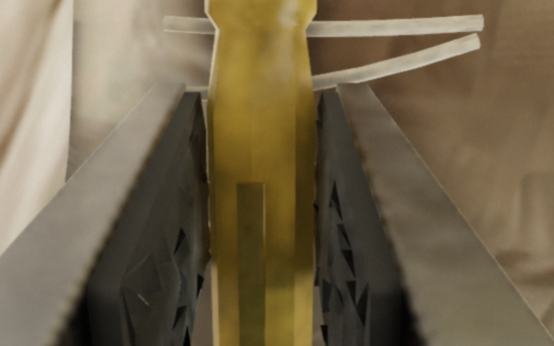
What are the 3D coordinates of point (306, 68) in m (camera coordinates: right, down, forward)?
(0.004, -0.013, 0.071)

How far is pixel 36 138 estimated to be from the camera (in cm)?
7.6

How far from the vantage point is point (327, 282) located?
0.06m

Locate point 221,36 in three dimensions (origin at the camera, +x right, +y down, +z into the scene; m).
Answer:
(-0.006, -0.016, 0.068)

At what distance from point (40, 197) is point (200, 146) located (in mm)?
26

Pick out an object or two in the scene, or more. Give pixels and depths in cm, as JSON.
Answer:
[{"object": "yellow screwdriver", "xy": [273, 106], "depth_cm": 6.8}]

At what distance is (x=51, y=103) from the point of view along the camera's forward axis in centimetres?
7.8

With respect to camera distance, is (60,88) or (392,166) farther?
(60,88)

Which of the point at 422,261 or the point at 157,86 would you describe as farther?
the point at 157,86

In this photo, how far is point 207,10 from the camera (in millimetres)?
69

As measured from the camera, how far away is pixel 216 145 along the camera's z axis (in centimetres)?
7.1

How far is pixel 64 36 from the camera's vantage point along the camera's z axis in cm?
7.9

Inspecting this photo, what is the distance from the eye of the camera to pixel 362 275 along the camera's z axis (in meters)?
0.04

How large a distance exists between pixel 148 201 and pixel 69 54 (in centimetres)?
4.3

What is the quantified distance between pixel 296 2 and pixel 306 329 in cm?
4.4

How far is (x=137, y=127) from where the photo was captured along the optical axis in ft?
0.20

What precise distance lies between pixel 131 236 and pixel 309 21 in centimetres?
3.9
